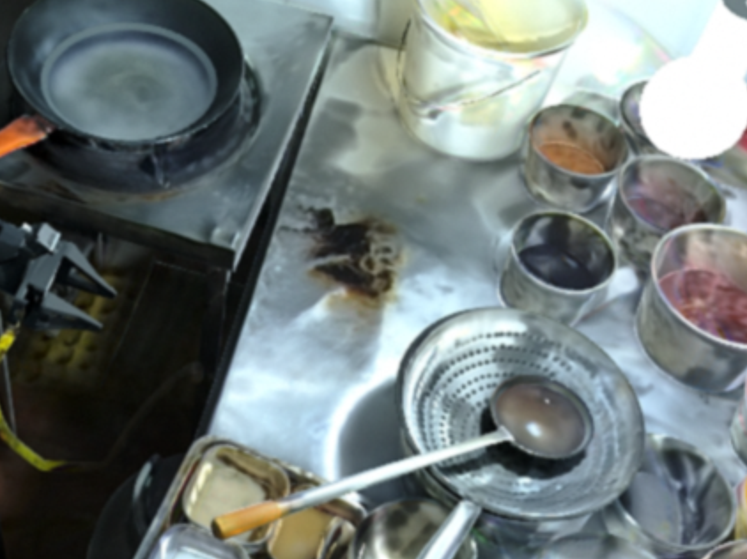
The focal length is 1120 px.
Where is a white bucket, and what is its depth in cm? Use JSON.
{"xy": [500, 11], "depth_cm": 172.6}
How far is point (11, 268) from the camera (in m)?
1.257
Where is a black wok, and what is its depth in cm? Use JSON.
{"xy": [142, 39], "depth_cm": 164.2}
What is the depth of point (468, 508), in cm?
113.7
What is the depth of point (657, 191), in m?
1.612
